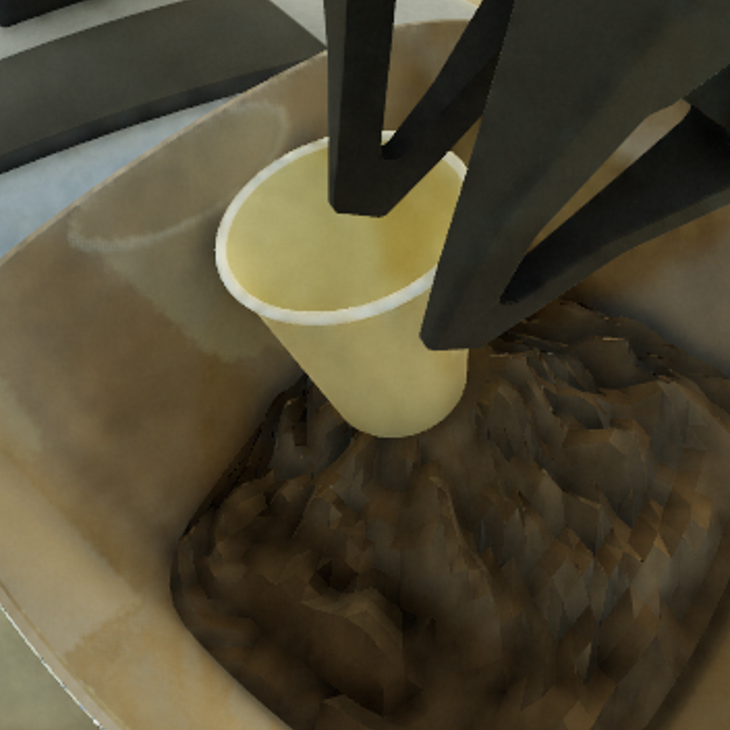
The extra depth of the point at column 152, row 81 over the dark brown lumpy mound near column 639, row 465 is 10.0 cm.
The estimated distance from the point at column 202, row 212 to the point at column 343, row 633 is 11.8 cm.
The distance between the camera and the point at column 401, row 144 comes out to 13.0 cm.
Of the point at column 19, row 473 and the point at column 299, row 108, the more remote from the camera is the point at column 299, row 108.
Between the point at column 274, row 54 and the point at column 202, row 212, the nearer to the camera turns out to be the point at column 202, row 212.
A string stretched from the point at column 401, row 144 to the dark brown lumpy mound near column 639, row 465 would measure 12.0 cm.
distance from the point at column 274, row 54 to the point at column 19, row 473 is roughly 24.4 cm
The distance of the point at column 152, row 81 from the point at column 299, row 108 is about 14.7 cm.
